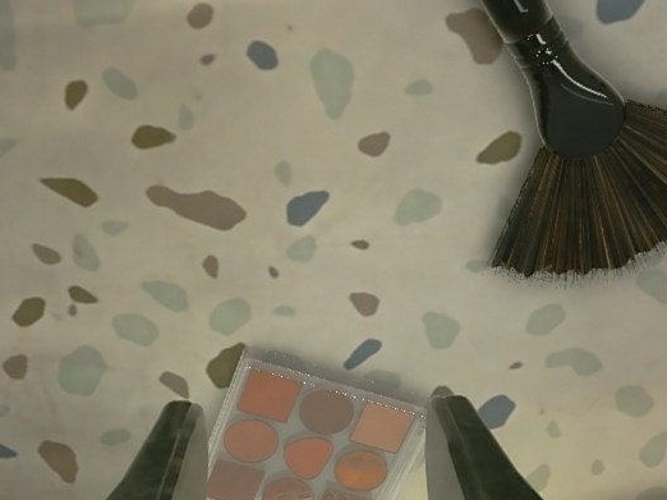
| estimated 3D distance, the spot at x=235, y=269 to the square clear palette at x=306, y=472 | 7.9 cm |
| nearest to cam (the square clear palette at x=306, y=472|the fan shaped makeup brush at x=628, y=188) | the fan shaped makeup brush |
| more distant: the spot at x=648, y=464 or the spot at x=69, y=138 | the spot at x=648, y=464 |
